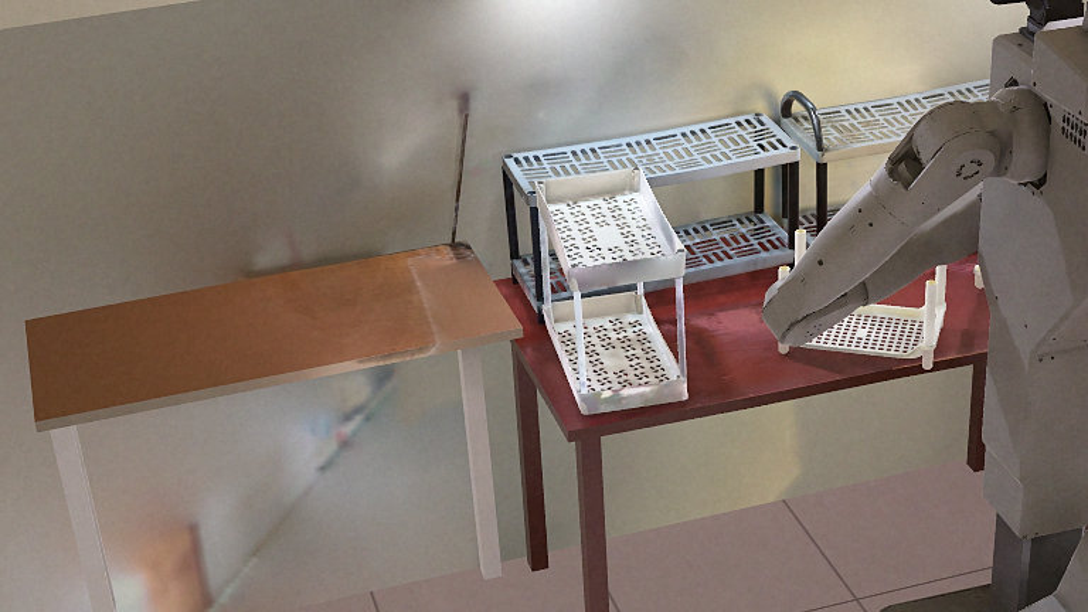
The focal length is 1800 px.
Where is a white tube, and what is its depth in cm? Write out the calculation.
Position in the image: (931, 291)
Edges: (928, 345), (931, 280)
Size in pixels = √((931 − 928)² + (345 − 280)²) = 65 px
Physical size ≈ 12.7 cm
Depth = focal length × physical size ÷ size in pixels = 1800 × 12.7 ÷ 65 = 351.7 cm
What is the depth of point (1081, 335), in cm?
300.7
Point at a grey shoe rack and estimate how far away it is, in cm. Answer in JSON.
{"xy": [735, 221], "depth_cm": 387.6}
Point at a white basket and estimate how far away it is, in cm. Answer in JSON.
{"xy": [894, 312], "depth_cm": 356.2}
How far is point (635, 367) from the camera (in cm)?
347.4
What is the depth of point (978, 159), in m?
2.857
